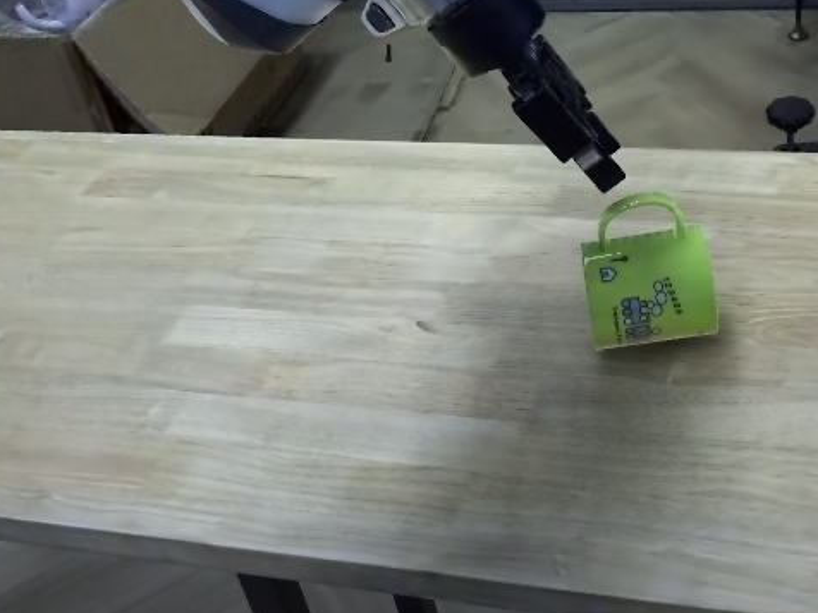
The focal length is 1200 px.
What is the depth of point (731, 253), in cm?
103.5
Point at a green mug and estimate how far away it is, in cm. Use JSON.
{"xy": [624, 297], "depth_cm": 90.1}
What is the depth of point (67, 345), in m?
1.038
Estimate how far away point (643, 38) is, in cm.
285.5
